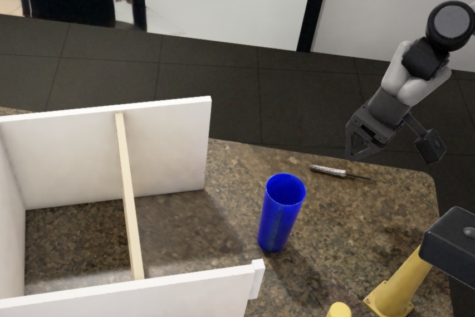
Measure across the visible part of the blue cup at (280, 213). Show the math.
True size ≈ 5.8 cm
Edge pixels: (262, 206), (295, 219)
Size in pixels = √((295 - 262)² + (219 - 206)²) = 35 px
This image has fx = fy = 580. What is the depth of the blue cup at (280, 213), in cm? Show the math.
Distance from the camera = focal length × true size / size in pixels = 580 × 5.8 / 35 = 96.1 cm
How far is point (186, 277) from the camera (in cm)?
71.8
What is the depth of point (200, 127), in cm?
96.6
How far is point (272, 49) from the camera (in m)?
2.761
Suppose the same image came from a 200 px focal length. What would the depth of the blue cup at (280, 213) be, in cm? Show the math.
Distance from the camera = focal length × true size / size in pixels = 200 × 5.8 / 35 = 33.1 cm
